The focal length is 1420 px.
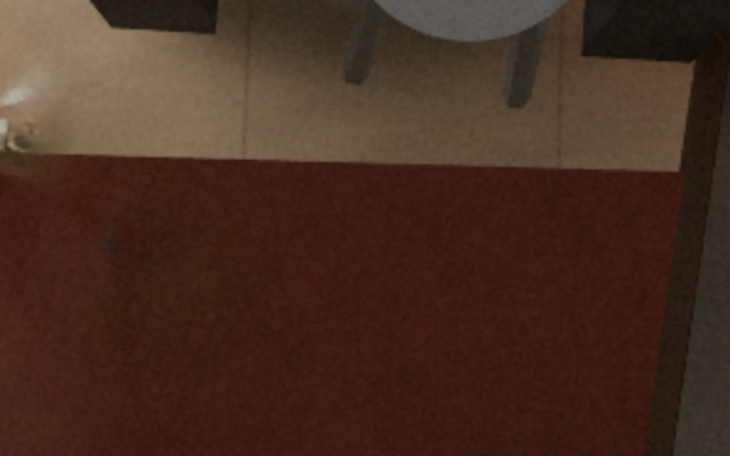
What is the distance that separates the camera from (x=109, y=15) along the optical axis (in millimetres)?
1803

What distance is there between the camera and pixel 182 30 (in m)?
1.864

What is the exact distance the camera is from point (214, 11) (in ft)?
6.041

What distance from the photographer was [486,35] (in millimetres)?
1440

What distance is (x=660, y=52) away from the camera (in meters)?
1.820

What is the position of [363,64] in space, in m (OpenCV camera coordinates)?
(-0.002, -0.202, 1.766)

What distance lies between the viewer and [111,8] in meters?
1.761

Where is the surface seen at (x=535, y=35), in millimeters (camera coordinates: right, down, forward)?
(183, -207, 1543)

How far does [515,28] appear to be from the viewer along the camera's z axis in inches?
56.65

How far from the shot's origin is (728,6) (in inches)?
61.80

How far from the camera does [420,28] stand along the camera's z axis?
145.0 centimetres

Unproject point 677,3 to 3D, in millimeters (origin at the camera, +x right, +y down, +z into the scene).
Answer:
(339, -244, 1572)

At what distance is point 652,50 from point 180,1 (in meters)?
0.595
